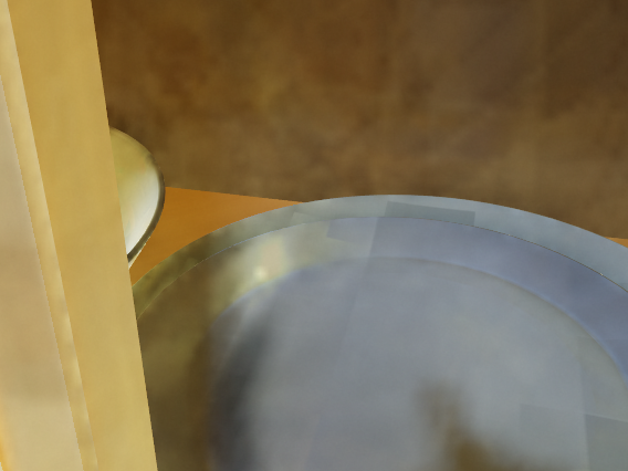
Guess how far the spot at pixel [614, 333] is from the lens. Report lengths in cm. 32.5 cm
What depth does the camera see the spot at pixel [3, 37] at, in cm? 6.9 cm
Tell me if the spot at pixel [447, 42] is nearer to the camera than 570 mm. yep
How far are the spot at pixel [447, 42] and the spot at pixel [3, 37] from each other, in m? 0.368 m
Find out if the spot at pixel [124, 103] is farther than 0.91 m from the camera nope
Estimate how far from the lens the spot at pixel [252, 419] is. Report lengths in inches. 11.2 in
